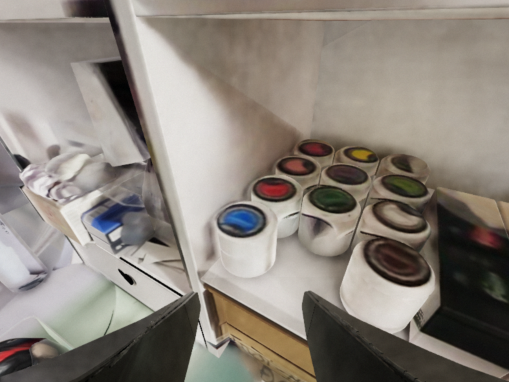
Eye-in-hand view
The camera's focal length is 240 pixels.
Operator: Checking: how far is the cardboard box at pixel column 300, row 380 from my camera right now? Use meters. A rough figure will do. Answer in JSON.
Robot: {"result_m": 0.19}
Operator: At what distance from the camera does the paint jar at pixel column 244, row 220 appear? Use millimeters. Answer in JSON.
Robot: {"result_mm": 137}
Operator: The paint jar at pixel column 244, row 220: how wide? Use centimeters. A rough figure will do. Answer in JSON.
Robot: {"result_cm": 3}
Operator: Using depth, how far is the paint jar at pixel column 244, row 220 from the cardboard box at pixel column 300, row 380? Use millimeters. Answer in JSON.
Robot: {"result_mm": 153}
